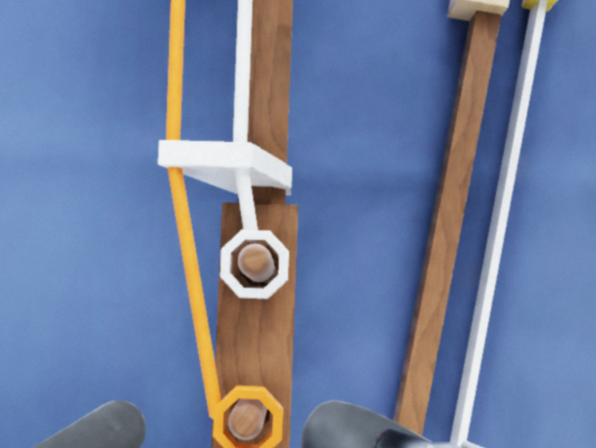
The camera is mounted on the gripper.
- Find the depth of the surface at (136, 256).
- 25.7 centimeters
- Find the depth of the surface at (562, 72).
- 26.8 centimeters
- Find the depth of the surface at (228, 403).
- 16.0 centimeters
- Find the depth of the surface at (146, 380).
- 25.2 centimeters
